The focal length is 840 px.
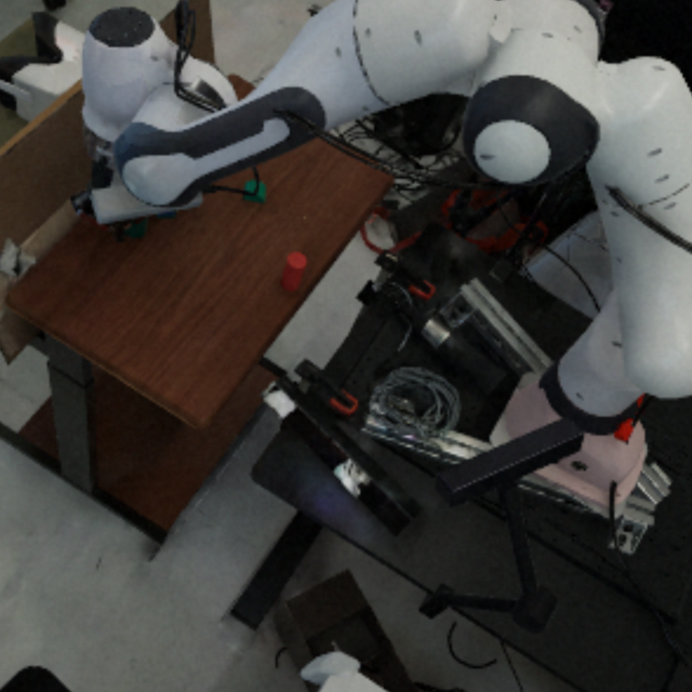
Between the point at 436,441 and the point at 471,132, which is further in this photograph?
the point at 436,441

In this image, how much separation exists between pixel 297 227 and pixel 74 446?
2.070 feet

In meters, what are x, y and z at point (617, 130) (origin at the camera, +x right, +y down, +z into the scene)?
(0.247, -0.192, 0.815)

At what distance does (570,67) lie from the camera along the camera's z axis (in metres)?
0.80

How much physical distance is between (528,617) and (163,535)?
1.02 m

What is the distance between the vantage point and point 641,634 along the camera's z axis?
1.21 metres

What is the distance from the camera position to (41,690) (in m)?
0.88

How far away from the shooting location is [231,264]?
1.32m

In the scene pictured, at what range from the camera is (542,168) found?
2.625 ft

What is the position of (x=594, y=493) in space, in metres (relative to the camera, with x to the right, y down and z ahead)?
(0.364, 0.218, 1.232)

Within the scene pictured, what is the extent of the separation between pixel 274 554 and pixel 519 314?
0.78 metres

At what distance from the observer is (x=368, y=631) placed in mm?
1704

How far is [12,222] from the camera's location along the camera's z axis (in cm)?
118.7

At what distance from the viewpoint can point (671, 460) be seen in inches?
53.92

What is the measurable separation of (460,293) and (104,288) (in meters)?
0.56

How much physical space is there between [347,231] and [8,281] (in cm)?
53.4

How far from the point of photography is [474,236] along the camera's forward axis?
7.413ft

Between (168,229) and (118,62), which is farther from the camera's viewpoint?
(168,229)

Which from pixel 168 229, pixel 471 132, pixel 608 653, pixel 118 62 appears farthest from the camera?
pixel 168 229

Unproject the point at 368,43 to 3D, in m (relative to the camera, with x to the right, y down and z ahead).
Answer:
(0.019, -0.275, 0.824)

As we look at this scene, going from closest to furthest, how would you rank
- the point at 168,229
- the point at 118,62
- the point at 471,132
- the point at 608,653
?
the point at 471,132, the point at 118,62, the point at 608,653, the point at 168,229

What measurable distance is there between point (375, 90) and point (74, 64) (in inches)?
33.92
